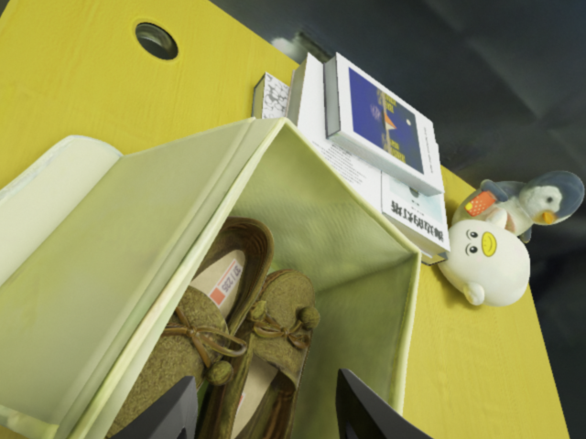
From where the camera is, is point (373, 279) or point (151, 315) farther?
point (373, 279)

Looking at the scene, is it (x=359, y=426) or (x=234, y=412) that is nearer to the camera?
(x=359, y=426)

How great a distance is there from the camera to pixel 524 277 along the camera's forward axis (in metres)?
0.67

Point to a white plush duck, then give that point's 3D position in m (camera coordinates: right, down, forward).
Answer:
(501, 272), at (0.367, 0.097, 0.642)

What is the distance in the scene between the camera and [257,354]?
0.997 feet

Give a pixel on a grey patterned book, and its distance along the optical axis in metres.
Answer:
(276, 101), 0.535 metres

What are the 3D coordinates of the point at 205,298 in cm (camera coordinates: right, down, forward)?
(-7.4, 6.7, 28.5)

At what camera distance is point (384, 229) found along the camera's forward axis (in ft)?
1.12

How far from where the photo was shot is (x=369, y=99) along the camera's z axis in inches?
22.29

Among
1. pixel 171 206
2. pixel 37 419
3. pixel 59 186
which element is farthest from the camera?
pixel 59 186

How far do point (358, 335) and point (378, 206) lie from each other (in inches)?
9.54

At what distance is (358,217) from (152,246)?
194mm

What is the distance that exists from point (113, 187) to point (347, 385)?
296 mm

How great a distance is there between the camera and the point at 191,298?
28.1 centimetres

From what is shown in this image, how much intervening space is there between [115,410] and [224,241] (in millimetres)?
251

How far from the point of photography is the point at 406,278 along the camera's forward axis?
342 millimetres

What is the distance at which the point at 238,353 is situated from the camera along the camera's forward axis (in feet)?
0.97

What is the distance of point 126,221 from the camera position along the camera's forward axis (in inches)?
9.90

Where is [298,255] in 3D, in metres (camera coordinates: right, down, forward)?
(0.006, 0.043, 0.403)
